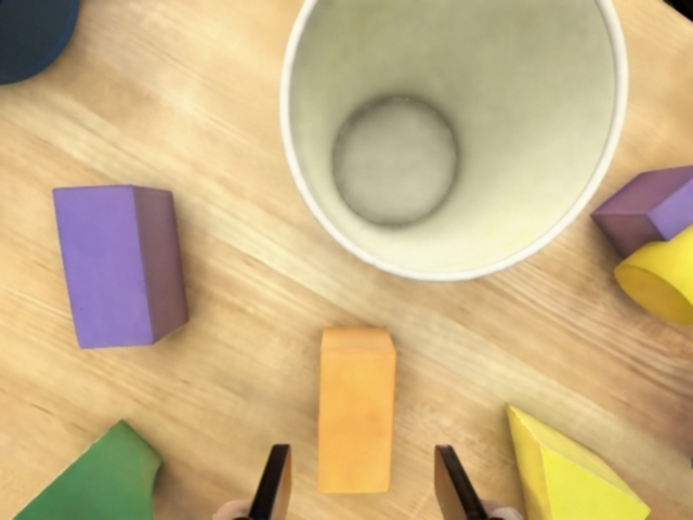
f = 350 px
Which one's further back, the spot at column 344, row 268 or the orange arch block at column 362, row 410? Answer: The spot at column 344, row 268.
Along the viewing direction, how far away is the purple rectangular block at column 103, row 221? Answer: Around 15.7 cm.
Find the distance between the yellow triangular block at column 544, row 458 and the camera. Answer: Around 17.7 cm.
Which is farther out, the spot at column 68, row 315 or the spot at column 136, row 275? Answer: The spot at column 68, row 315.
Give me the depth of the spot at column 97, row 64. Answer: Around 18.5 cm.
What's the length of the vector from the yellow triangular block at column 544, row 458 to the spot at column 97, row 64? Answer: Around 31.2 cm.
Estimate the camera's range to the spot at column 143, row 33. Answer: Around 18.3 cm.
